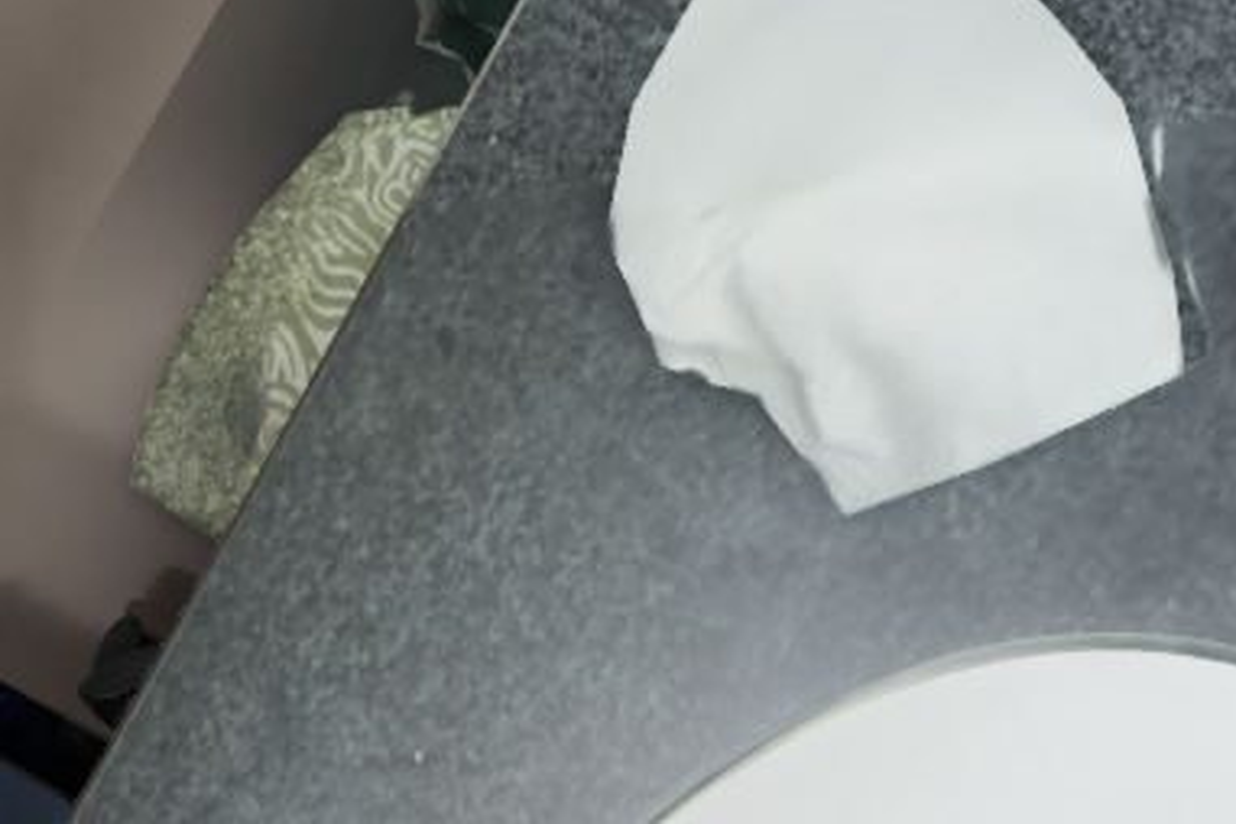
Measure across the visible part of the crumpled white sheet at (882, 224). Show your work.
Actual size ≈ 14.1 cm
Opposite edges: (697, 377), (1086, 57)
Size in pixels = √((1086 - 697)² + (377 - 57)²) = 504 px
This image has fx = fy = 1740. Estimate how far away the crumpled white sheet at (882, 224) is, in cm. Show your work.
Distance from the camera = focal length × actual size / size in pixels = 1740 × 14.1 / 504 = 48.7 cm
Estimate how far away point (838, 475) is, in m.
0.472
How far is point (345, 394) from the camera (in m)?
0.484
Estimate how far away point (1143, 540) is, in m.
0.470
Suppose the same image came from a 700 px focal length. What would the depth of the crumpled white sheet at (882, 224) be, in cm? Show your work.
Distance from the camera = focal length × actual size / size in pixels = 700 × 14.1 / 504 = 19.6 cm
